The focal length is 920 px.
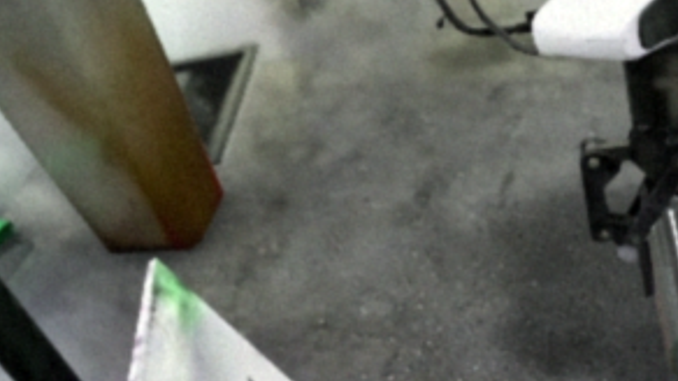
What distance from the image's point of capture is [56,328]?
80.7cm

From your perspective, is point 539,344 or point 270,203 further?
point 270,203

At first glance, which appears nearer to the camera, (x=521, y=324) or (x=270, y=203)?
(x=521, y=324)

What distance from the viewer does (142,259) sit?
847 millimetres

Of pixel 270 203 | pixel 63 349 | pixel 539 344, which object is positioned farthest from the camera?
pixel 270 203

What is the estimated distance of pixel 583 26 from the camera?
43.5 cm

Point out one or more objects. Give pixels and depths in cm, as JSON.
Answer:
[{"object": "tall tapered vase", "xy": [98, 105], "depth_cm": 73.8}]

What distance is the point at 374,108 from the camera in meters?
0.926

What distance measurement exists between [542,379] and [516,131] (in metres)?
0.289

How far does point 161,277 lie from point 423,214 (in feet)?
1.301

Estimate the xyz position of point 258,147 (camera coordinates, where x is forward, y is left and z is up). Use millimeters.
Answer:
(933, 76, 42)

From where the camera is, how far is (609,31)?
0.422 metres

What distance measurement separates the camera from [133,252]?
85.1cm

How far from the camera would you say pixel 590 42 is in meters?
0.433

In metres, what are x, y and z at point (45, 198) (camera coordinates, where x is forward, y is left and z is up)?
(0.976, 0.289, -0.009)

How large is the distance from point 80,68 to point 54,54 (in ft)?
0.063

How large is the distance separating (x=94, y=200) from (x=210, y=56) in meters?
0.344

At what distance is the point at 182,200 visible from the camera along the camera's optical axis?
0.810 meters
